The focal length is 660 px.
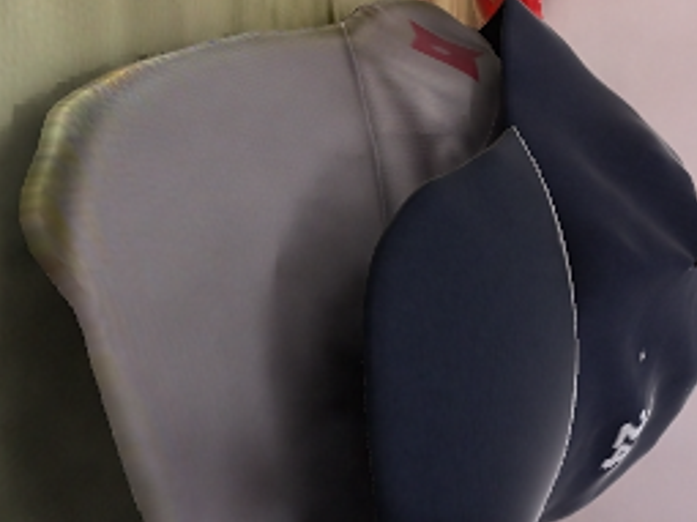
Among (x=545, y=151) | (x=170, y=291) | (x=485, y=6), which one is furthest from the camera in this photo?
(x=485, y=6)

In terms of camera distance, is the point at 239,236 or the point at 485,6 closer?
the point at 239,236

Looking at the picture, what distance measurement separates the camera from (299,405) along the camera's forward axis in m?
0.112

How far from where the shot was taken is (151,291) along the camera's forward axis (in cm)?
9.1

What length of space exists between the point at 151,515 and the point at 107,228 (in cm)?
3.6

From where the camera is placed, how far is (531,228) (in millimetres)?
146

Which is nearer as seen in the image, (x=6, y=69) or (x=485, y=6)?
(x=6, y=69)

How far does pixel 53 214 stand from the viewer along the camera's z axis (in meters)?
0.085

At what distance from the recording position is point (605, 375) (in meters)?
0.160

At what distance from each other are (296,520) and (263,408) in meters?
0.020

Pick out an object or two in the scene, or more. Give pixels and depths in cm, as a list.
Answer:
- navy blue cap (610, 318): 15.9 cm

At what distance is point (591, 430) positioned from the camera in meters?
0.164

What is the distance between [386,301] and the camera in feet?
0.336

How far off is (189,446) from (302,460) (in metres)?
0.028

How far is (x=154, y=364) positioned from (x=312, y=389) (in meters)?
0.036

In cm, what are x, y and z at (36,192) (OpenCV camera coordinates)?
(-3.5, -0.8, 8.5)

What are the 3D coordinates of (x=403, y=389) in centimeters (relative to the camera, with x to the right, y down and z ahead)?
(0.9, 1.9, 9.7)

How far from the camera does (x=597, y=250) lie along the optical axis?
0.509 ft
